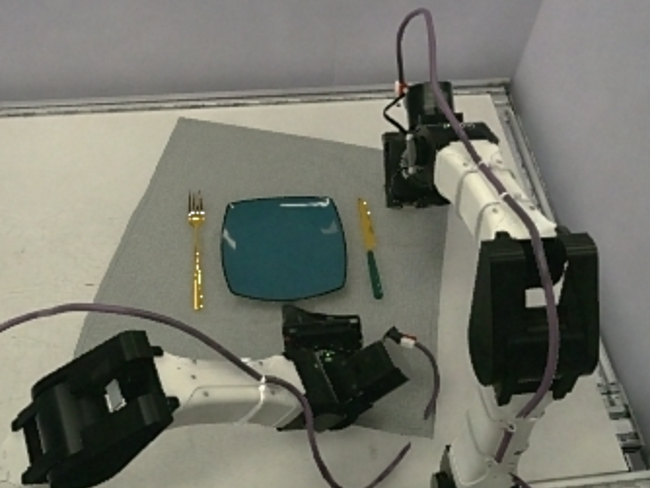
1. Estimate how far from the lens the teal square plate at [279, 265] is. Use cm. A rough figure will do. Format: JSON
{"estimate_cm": 108}
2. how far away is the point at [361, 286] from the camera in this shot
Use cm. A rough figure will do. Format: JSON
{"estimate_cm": 108}
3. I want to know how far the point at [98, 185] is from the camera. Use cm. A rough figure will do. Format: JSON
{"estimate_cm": 116}
